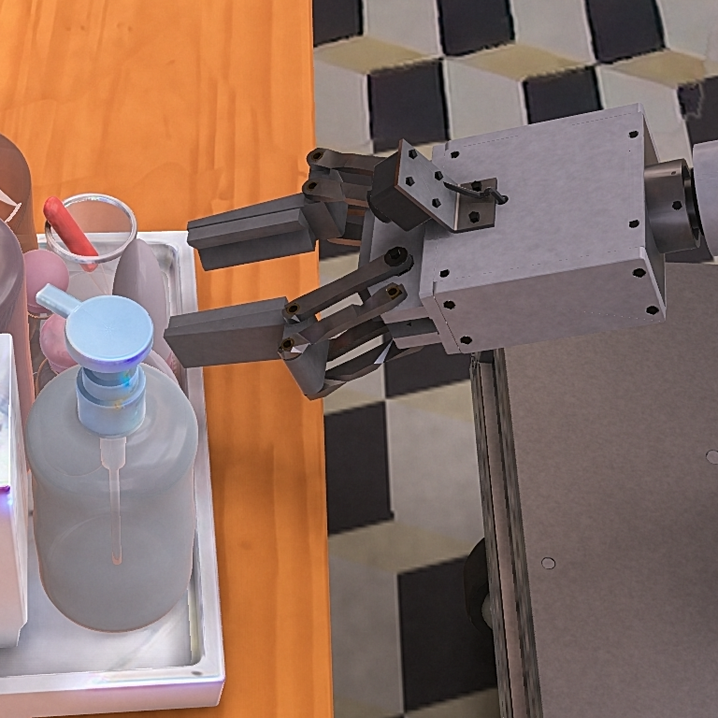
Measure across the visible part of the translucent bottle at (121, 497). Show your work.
True size ≈ 6.4 cm
Opposite edges: (32, 499), (193, 496)
Apparent size = √((193 − 32)² + (499 − 496)²) = 161 px
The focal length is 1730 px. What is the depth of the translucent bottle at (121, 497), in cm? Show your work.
Depth = focal length × true size / apparent size = 1730 × 6.4 / 161 = 68.8 cm
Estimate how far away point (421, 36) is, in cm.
215.3
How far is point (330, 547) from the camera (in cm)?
168.0
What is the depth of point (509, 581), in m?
1.296
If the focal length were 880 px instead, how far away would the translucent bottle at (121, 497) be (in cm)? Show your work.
Depth = focal length × true size / apparent size = 880 × 6.4 / 161 = 35.0 cm
